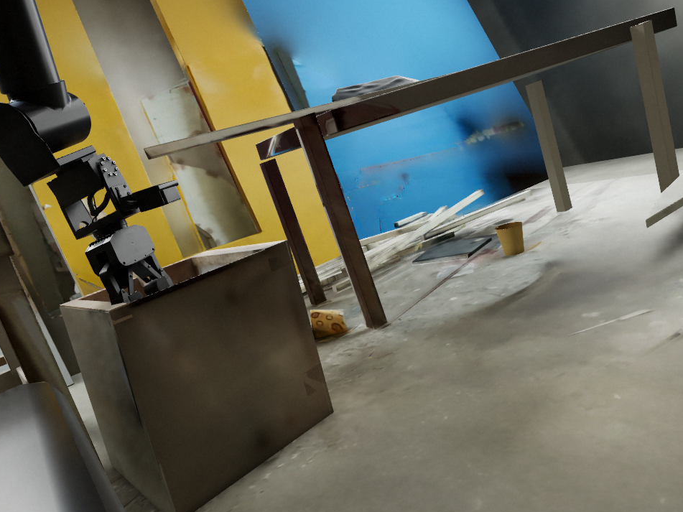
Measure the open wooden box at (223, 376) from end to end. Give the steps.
Actual size ≈ 40.7 cm
Edges: (96, 419), (316, 346)
Size in pixels = √((316 - 96)² + (419 - 346)²) = 232 px
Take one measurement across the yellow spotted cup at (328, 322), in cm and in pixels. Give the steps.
Actual size ≈ 8.7 cm
Edges: (311, 325), (346, 320)
Size in pixels = √((346 - 311)² + (325 - 320)²) = 35 px
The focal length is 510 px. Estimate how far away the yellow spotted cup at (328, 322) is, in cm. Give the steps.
Depth = focal length × actual size / size in pixels = 510 × 8.7 / 35 = 126.8 cm
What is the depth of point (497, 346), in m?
0.966
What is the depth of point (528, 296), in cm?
116.8
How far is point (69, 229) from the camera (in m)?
1.595
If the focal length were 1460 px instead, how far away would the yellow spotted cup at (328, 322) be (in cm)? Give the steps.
Depth = focal length × actual size / size in pixels = 1460 × 8.7 / 35 = 362.9 cm
